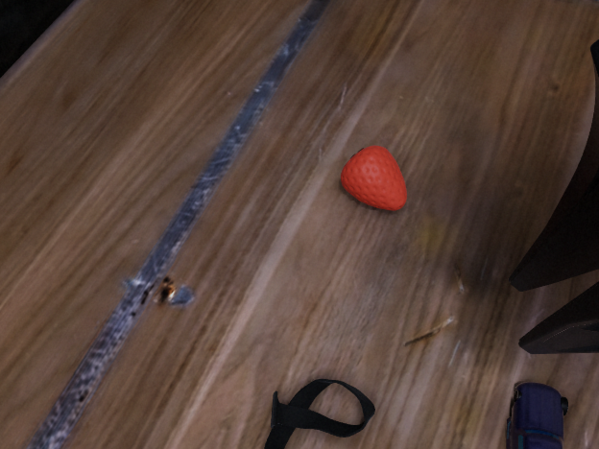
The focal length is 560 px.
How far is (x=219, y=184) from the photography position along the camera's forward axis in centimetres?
44.9

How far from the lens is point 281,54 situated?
52.8 cm

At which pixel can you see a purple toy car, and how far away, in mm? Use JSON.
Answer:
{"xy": [545, 407], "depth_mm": 327}

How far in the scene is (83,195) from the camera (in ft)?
1.483

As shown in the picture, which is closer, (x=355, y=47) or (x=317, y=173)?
(x=317, y=173)

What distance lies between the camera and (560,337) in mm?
224

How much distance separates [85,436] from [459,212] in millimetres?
304

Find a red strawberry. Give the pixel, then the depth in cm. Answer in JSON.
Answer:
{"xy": [373, 178], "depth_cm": 39.9}

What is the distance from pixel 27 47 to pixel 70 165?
0.194 m

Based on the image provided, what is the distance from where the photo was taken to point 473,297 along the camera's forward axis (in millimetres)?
382

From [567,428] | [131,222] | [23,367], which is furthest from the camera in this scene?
[131,222]

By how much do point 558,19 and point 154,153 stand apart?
0.377m

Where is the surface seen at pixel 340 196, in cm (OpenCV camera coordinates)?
(3.1, -2.1, 43.5)

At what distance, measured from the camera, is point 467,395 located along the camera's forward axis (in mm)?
346

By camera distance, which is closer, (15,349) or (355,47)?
(15,349)

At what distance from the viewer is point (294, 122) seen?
1.576 ft

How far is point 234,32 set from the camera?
55.0cm

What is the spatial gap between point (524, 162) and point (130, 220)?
1.014 ft

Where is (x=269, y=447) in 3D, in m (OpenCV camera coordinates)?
(-0.018, 0.133, 0.321)
